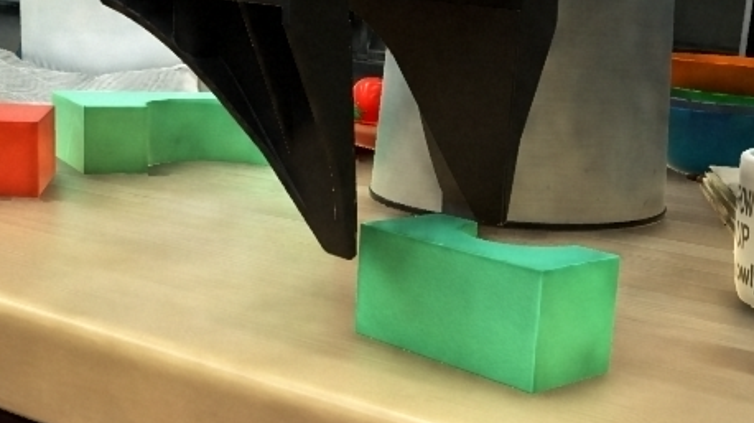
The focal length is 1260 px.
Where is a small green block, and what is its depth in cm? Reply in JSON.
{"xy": [519, 297], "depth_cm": 35.3}
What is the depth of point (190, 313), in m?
0.42
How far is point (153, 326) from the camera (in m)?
0.40
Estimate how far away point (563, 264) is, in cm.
35.5
